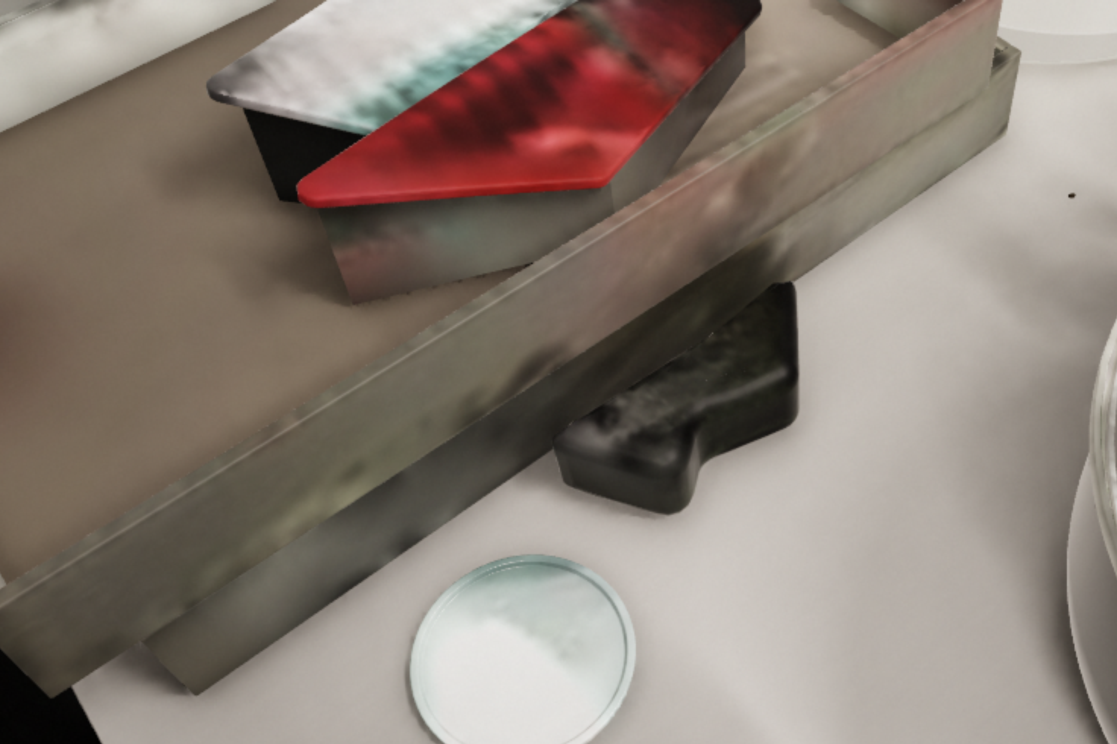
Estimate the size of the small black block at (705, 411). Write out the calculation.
Real size ≈ 9.2 cm
Opposite edges: (588, 493), (798, 348)
Apparent size = √((798 - 588)² + (493 - 348)²) = 255 px
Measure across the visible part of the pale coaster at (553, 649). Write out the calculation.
Real size ≈ 7.7 cm
Opposite edges: (411, 682), (634, 635)
Apparent size = √((634 - 411)² + (682 - 635)²) = 228 px
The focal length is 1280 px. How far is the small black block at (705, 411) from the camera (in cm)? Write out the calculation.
Distance from the camera = focal length · real size / apparent size = 1280 · 9.2 / 255 = 46.2 cm
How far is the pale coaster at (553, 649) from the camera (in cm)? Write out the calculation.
Distance from the camera = focal length · real size / apparent size = 1280 · 7.7 / 228 = 43.2 cm
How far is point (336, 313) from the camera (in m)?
0.45
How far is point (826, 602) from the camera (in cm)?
44.2
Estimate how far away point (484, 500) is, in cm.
47.7
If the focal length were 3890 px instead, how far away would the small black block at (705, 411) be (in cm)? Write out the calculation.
Distance from the camera = focal length · real size / apparent size = 3890 · 9.2 / 255 = 140.3 cm
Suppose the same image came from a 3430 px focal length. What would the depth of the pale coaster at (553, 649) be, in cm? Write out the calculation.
Distance from the camera = focal length · real size / apparent size = 3430 · 7.7 / 228 = 115.8 cm
